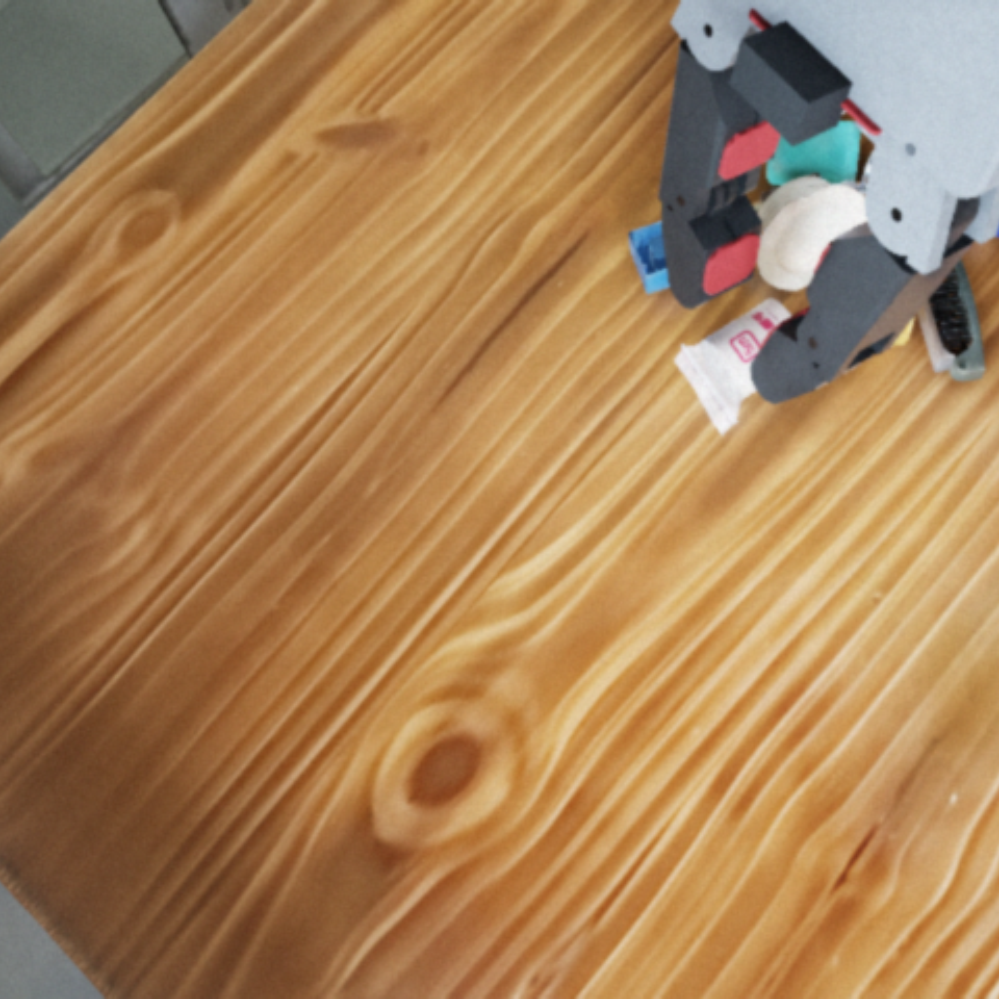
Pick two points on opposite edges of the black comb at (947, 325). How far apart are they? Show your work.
Actual size ~ 2.9 cm
Opposite edges: (924, 332), (978, 317)
Apparent size = sqrt((978 - 924)**2 + (332 - 317)**2) = 56 px
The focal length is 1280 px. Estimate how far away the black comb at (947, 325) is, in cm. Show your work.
Depth = focal length * actual size / apparent size = 1280 * 2.9 / 56 = 66.3 cm
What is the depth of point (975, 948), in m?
0.587
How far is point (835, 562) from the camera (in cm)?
66.3
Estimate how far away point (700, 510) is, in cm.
68.3
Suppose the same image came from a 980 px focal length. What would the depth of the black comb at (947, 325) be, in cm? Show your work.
Depth = focal length * actual size / apparent size = 980 * 2.9 / 56 = 50.8 cm
